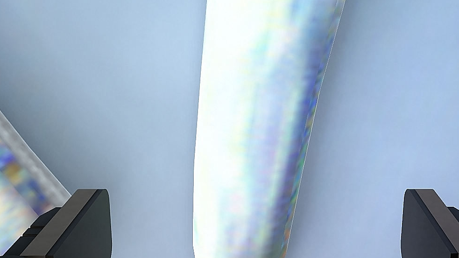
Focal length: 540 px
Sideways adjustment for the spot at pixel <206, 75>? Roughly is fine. 2 centimeters to the left
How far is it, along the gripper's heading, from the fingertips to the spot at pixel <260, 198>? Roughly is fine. 5 centimeters
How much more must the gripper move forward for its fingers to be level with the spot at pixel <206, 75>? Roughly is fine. 5 centimeters
